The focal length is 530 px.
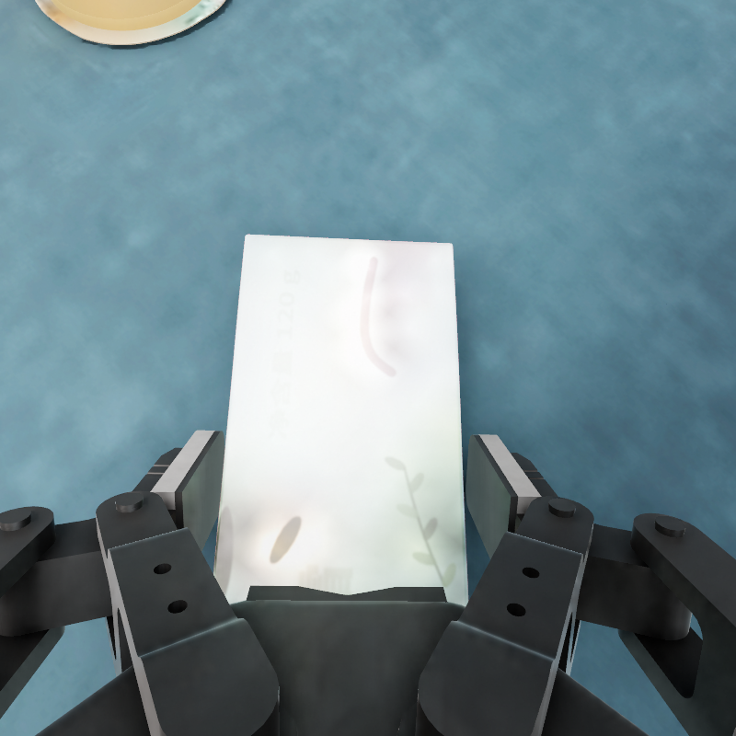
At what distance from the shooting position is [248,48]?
0.21 metres

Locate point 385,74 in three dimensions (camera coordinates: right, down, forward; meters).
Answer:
(0.007, -0.122, 0.213)

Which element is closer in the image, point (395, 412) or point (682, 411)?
point (395, 412)

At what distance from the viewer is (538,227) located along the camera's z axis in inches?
7.80

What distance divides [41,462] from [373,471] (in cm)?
11.2

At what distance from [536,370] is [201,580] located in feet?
0.45

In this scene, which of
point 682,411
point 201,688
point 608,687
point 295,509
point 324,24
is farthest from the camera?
point 324,24

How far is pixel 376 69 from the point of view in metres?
0.21

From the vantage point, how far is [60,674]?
0.15m

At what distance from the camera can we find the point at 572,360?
0.19 metres

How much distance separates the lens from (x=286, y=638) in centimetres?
7.5

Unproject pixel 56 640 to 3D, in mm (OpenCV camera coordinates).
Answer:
(-59, 51, 102)

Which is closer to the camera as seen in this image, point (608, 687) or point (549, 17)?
point (608, 687)

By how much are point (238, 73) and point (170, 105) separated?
0.101ft

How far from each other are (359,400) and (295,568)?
42 millimetres

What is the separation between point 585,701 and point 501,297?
14.1 centimetres

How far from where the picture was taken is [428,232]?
0.20 m

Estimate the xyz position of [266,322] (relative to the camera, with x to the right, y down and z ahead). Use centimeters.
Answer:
(-2.7, -1.2, 13.9)

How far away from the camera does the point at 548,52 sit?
21.9cm

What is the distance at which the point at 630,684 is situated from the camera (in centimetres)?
16.2

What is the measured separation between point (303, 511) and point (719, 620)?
0.08m

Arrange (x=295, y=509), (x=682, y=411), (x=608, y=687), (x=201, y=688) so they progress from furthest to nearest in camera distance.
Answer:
(x=682, y=411) → (x=608, y=687) → (x=295, y=509) → (x=201, y=688)

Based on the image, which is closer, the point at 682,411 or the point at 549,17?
the point at 682,411
